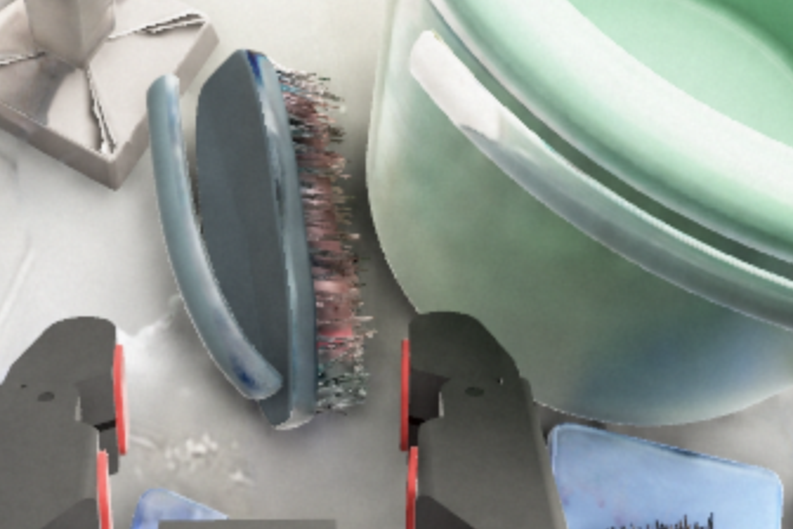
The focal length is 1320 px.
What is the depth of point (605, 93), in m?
0.307
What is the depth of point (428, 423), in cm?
38.8
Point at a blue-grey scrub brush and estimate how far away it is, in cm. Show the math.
Location: (307, 350)
Edge pixels: (229, 54), (300, 424)
Apparent size = √((300 - 229)² + (424 - 54)²) = 377 px
Actual size ≈ 16.7 cm
Depth = focal length × actual size / apparent size = 1320 × 16.7 / 377 = 58.5 cm
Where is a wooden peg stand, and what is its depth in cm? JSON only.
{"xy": [74, 50], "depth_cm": 58.4}
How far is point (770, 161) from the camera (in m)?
0.301
